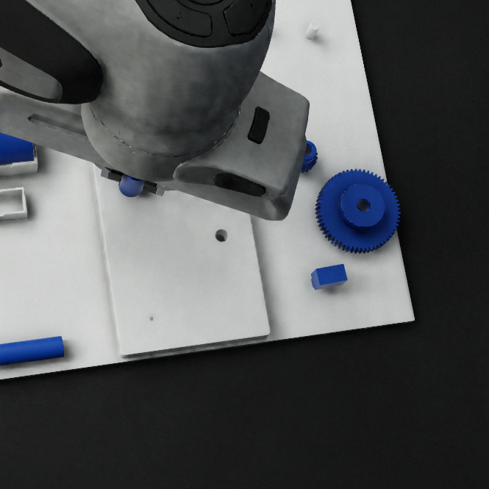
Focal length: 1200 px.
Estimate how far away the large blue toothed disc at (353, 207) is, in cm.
87.5
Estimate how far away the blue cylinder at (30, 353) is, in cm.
81.8
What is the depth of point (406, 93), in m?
0.932
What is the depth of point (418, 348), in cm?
88.2
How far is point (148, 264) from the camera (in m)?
0.835
